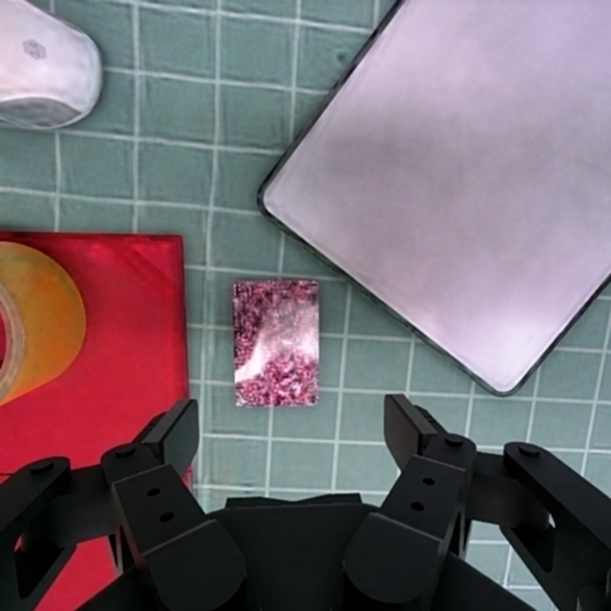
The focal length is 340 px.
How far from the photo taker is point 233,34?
206mm

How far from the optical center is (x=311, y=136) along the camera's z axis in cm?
21.2

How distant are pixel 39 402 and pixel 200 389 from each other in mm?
104

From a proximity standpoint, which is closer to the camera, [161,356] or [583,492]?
[583,492]

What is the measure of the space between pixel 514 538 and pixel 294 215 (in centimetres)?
18.6

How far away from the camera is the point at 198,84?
20.9cm

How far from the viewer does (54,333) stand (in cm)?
18.9

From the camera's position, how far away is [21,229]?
21.4cm

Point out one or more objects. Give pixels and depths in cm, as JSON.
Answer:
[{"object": "yellow tape roll", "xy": [47, 341], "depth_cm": 18.3}, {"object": "pink card", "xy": [278, 314], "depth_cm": 22.7}]

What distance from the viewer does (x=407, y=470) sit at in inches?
3.05

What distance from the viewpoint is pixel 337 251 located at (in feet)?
0.728

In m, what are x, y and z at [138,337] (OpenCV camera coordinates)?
(-0.109, 0.021, 0.222)

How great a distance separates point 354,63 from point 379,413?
0.752 ft

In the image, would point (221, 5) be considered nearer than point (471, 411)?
Yes

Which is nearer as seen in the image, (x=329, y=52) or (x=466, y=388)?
(x=329, y=52)

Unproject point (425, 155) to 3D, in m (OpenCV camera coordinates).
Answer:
(0.077, -0.096, 0.217)

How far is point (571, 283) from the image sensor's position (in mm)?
234

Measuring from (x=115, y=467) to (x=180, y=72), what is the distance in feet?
0.726
